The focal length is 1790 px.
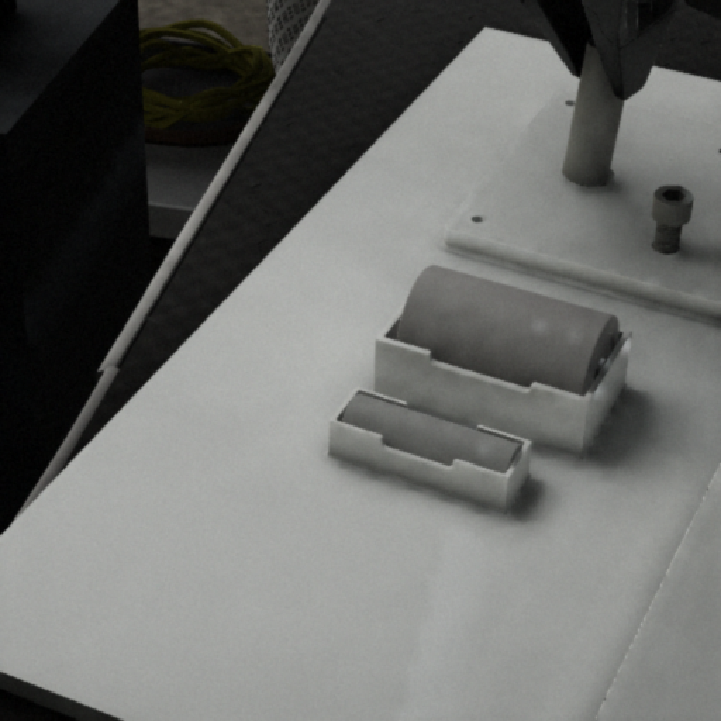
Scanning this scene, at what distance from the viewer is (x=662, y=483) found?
0.502m

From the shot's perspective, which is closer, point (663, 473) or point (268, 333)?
point (663, 473)

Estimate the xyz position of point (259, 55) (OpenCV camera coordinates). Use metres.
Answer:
(-0.115, -0.347, 2.040)

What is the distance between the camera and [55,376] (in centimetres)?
76.1

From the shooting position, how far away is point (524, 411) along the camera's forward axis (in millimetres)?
509

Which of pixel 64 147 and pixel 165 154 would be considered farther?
pixel 165 154

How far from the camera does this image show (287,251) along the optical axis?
591mm

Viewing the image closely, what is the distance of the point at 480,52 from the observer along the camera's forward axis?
0.710 m

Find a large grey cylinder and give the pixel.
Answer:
(538, 345)

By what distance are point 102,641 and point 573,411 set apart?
147 millimetres

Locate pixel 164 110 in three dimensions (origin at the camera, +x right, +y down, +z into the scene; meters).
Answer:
(-0.215, -0.274, 1.962)

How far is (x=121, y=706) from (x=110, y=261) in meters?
0.398

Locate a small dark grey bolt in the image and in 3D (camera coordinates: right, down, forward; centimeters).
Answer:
(672, 204), at (9.9, -4.9, 56.9)

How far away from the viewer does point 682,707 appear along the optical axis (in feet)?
1.368

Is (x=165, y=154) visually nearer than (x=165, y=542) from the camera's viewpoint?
No

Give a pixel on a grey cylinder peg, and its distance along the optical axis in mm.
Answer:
(592, 141), 605 mm

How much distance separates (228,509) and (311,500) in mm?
23

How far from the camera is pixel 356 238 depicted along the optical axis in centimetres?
59.9

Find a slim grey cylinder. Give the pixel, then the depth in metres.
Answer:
(421, 431), 0.495 metres

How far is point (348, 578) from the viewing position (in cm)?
46.8

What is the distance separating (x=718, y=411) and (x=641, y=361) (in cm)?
3.1
